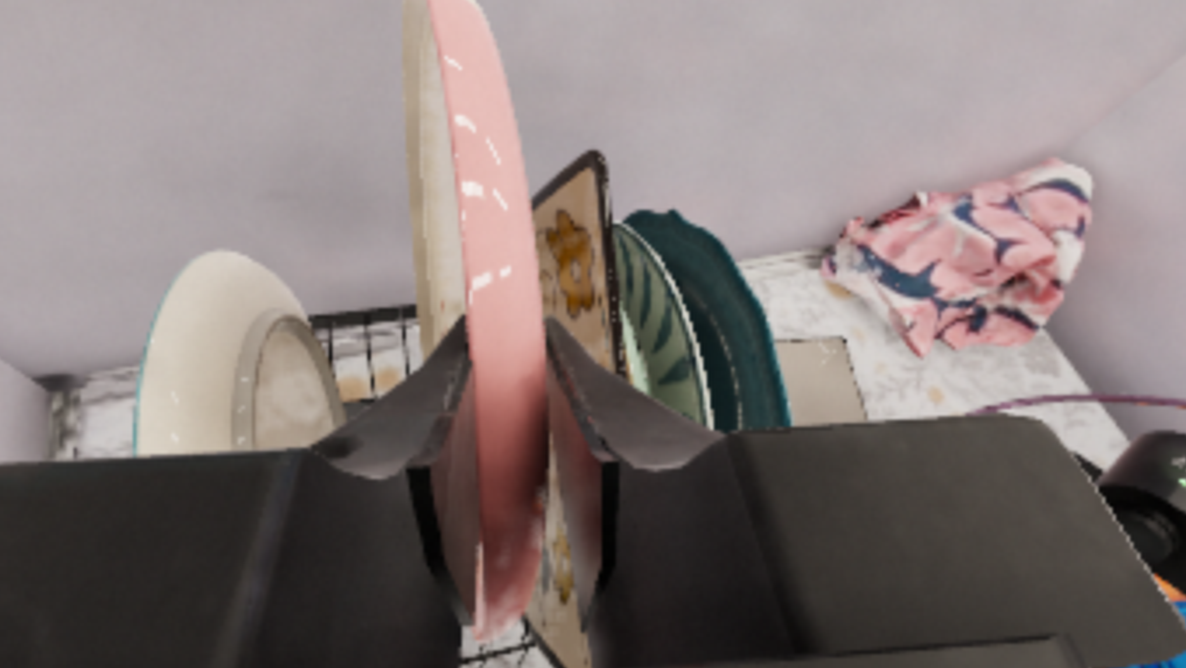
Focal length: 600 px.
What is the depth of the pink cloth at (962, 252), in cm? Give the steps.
Real size: about 19.3 cm
Edge pixels: (947, 193), (986, 345)
Apparent size = sqrt((986 - 947)^2 + (345 - 193)^2) = 157 px
Depth = focal length * real size / apparent size = 600 * 19.3 / 157 = 73.8 cm
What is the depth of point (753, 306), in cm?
25.4
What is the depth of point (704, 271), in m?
0.290
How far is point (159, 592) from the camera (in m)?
0.028
